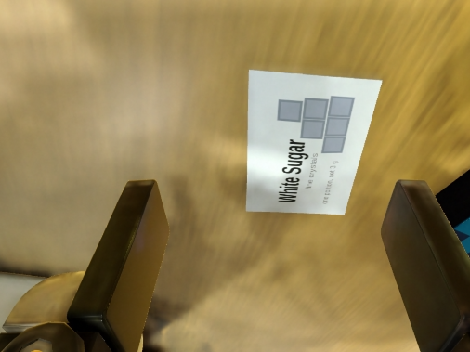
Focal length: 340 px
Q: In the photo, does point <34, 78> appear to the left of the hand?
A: Yep
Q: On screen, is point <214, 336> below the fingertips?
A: Yep.
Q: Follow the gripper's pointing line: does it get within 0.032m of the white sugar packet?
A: Yep
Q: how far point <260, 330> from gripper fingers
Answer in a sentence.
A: The separation between the fingertips and point <260, 330> measures 0.15m.
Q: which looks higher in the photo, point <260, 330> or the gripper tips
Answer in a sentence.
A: The gripper tips are higher in the photo.
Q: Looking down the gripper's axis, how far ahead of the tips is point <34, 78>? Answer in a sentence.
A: The approach-axis offset between the TCP and point <34, 78> is 0.02m.
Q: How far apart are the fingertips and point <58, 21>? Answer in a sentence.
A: The distance from the fingertips to point <58, 21> is 0.07m.
